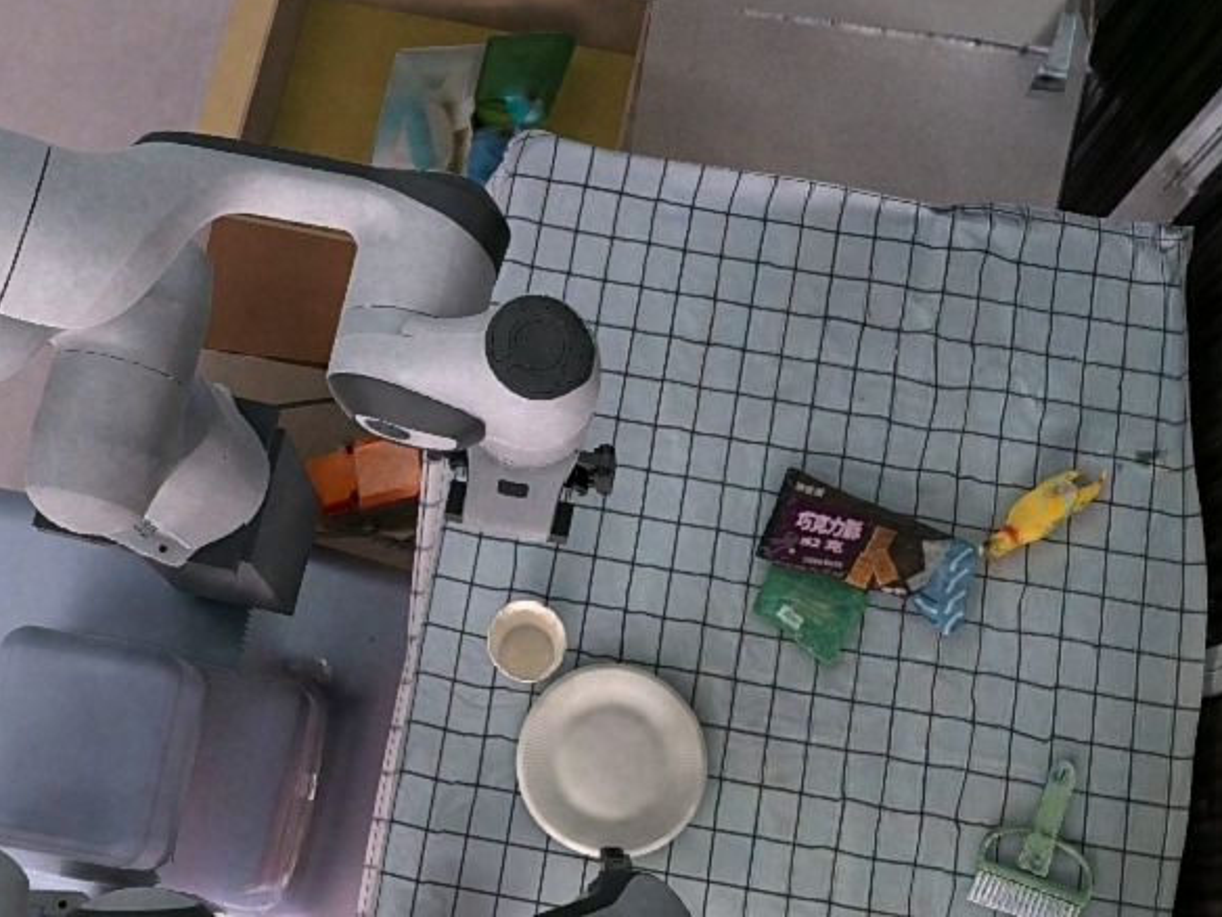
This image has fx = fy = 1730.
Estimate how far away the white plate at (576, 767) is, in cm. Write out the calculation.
True size ≈ 17.9 cm
Opposite edges: (516, 759), (707, 759)
Size in pixels = 707 − 516 = 191 px
Distance = focal length × true size / size in pixels = 1730 × 17.9 / 191 = 162.1 cm
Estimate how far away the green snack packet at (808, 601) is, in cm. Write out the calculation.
True size ≈ 9.6 cm
Opposite edges: (768, 573), (851, 632)
Size in pixels = √((851 − 768)² + (632 − 573)²) = 102 px
Distance = focal length × true size / size in pixels = 1730 × 9.6 / 102 = 162.8 cm
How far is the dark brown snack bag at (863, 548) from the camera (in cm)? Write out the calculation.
True size ≈ 19.9 cm
Opposite edges: (772, 511), (968, 591)
Size in pixels = √((968 − 772)² + (591 − 511)²) = 212 px
Distance = focal length × true size / size in pixels = 1730 × 19.9 / 212 = 162.4 cm
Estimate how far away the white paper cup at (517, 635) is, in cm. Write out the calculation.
True size ≈ 7.3 cm
Opposite edges: (492, 623), (562, 658)
Size in pixels = √((562 − 492)² + (658 − 623)²) = 78 px
Distance = focal length × true size / size in pixels = 1730 × 7.3 / 78 = 161.9 cm
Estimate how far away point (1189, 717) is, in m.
1.631
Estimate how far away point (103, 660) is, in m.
1.655
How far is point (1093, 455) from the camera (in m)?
1.715
